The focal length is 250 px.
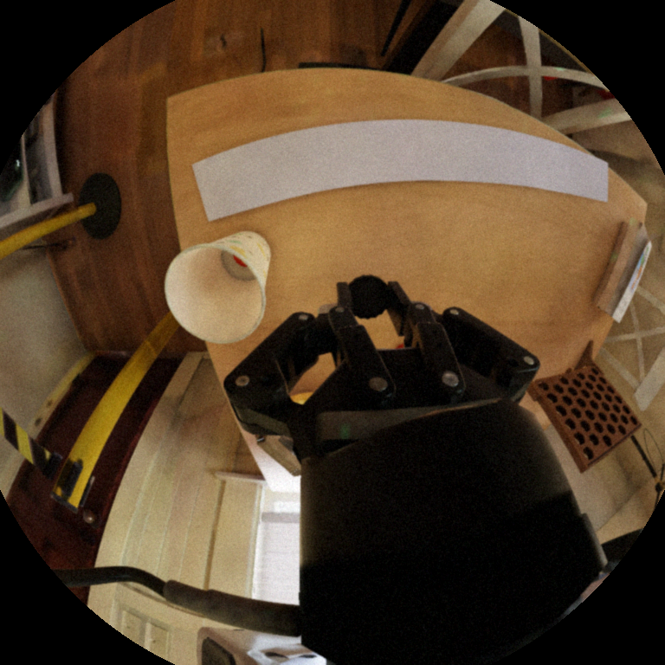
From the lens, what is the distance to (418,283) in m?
0.303

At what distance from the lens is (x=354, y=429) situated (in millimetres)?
67

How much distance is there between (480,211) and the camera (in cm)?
24.9

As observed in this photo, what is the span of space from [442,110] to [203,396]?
121.9cm

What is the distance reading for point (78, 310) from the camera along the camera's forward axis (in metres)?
1.054

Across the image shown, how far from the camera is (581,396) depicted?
11.97 inches

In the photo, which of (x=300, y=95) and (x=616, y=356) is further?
(x=616, y=356)

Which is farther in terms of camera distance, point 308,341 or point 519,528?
point 308,341

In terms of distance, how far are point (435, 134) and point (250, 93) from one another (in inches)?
7.89

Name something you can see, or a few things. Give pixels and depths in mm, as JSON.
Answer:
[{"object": "white chair", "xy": [436, 67], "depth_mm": 208}, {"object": "white paper cup", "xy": [205, 275], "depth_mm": 236}, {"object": "book", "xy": [615, 300], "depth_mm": 264}, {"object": "brown game rack", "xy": [601, 404], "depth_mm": 274}, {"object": "black disc", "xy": [373, 294], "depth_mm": 167}, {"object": "white paper strip", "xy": [477, 146], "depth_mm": 202}]

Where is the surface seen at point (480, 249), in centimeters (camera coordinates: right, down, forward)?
(19.0, -10.6, 27.7)

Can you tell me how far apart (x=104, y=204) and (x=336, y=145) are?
125.0cm

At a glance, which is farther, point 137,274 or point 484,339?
point 137,274

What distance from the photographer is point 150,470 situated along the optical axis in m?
0.666

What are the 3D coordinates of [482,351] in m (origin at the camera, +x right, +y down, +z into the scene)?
(0.076, 0.010, 0.112)

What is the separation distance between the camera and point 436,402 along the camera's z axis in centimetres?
7.7

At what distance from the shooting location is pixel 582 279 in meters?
0.295

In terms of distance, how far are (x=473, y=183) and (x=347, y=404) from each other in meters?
0.296
